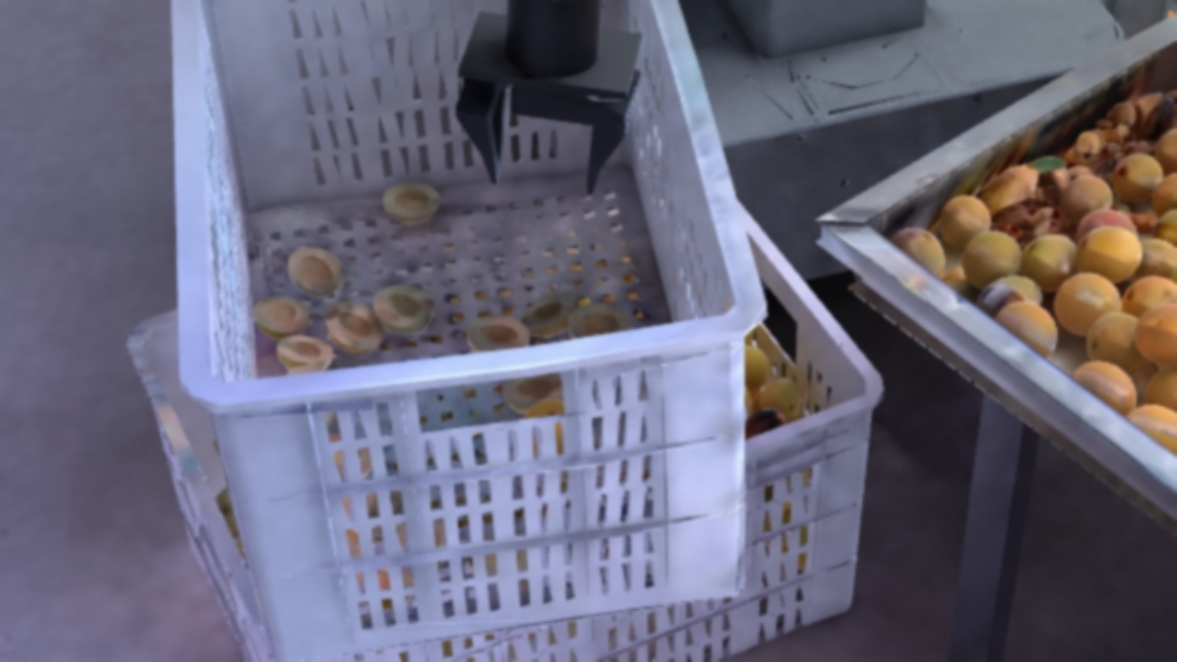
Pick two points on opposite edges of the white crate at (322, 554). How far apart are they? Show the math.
Actual size ≈ 35.7 cm
Edge pixels: (178, 332), (762, 319)
Size in pixels = sqrt((762 - 178)^2 + (332 - 319)^2) = 584 px
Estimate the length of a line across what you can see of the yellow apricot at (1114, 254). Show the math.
Actual size ≈ 4.4 cm
Edge pixels: (1077, 243), (1139, 262)
Size in pixels = sqrt((1139 - 1077)^2 + (262 - 243)^2) = 65 px
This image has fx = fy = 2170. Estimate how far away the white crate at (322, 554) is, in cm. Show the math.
Distance = focal length * actual size / size in pixels = 2170 * 35.7 / 584 = 132.7 cm
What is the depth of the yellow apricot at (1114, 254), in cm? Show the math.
Distance = focal length * actual size / size in pixels = 2170 * 4.4 / 65 = 146.9 cm
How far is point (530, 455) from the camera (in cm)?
137.8
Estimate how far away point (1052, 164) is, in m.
1.595
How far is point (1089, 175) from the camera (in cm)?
161.9
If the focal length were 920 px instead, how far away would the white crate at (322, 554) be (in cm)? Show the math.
Distance = focal length * actual size / size in pixels = 920 * 35.7 / 584 = 56.2 cm
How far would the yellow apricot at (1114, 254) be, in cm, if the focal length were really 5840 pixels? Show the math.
Distance = focal length * actual size / size in pixels = 5840 * 4.4 / 65 = 395.3 cm
